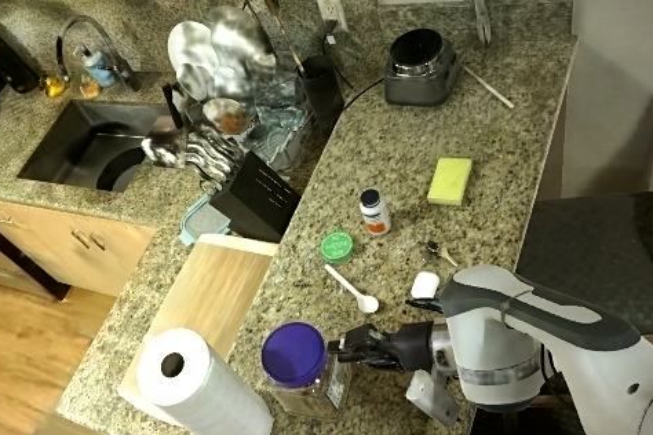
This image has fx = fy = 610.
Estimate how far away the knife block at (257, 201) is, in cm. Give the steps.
Physical size ≈ 18.7 cm
Endpoints: (231, 230), (280, 177)
Apparent size = √((280 − 231)² + (230 − 177)²) = 72 px
Depth = focal length × physical size / apparent size = 610 × 18.7 / 72 = 158.4 cm
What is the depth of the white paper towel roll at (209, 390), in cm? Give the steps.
Physical size ≈ 12.6 cm
Endpoints: (178, 422), (232, 368)
Apparent size = √((232 − 178)² + (422 − 368)²) = 76 px
Depth = focal length × physical size / apparent size = 610 × 12.6 / 76 = 101.1 cm
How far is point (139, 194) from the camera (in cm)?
183.0
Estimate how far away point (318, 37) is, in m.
1.722
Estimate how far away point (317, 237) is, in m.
1.372
